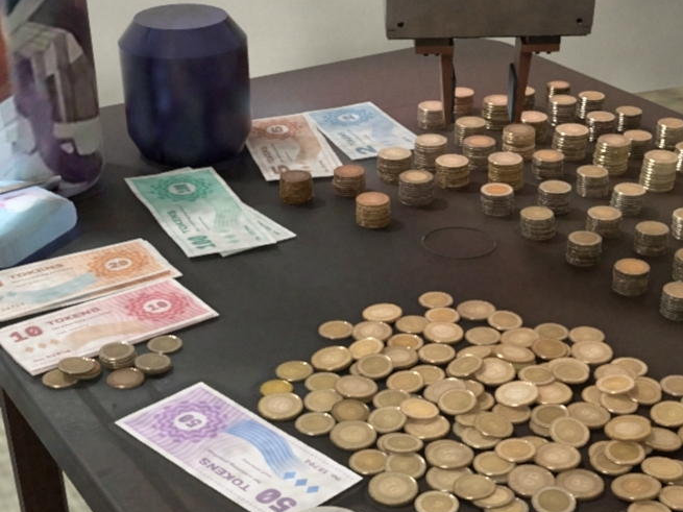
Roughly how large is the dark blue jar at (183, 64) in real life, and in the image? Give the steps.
Physical size ≈ 14.3 cm
Edges: (179, 4), (192, 166)
Size in the image = √((192 − 179)² + (166 − 4)²) = 163 px
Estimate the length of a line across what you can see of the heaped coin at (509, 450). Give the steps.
Physical size ≈ 2.4 cm
Edges: (495, 453), (535, 447)
Size in the image = √((535 − 495)² + (453 − 447)²) = 40 px
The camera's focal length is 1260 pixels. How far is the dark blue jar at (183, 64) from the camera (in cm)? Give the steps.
Depth = focal length × physical size ÷ size in the image = 1260 × 14.3 ÷ 163 = 110.5 cm
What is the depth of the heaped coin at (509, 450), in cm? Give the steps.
Depth = focal length × physical size ÷ size in the image = 1260 × 2.4 ÷ 40 = 75.6 cm
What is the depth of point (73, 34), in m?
0.995
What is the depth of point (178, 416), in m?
0.765
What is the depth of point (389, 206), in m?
1.001
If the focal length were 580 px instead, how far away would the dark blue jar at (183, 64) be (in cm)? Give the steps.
Depth = focal length × physical size ÷ size in the image = 580 × 14.3 ÷ 163 = 50.9 cm
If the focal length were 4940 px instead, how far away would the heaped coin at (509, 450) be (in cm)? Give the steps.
Depth = focal length × physical size ÷ size in the image = 4940 × 2.4 ÷ 40 = 296.4 cm
